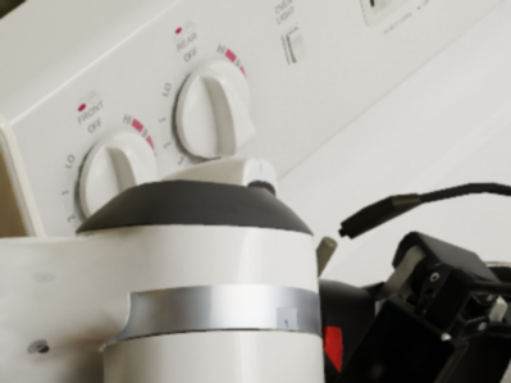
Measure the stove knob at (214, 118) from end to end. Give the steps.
Actual span: about 5.0 cm
Opposite edges: (205, 62), (220, 156)
Span in the image = sqrt((220 - 205)^2 + (156 - 62)^2) = 95 px
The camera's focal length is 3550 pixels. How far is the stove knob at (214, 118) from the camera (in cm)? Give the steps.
Depth = focal length * actual span / span in the image = 3550 * 5.0 / 95 = 186.8 cm
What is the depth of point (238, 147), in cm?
183.5
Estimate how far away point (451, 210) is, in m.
2.070
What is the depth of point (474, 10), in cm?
199.8
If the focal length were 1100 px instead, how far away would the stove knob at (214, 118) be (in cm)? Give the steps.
Depth = focal length * actual span / span in the image = 1100 * 5.0 / 95 = 57.9 cm
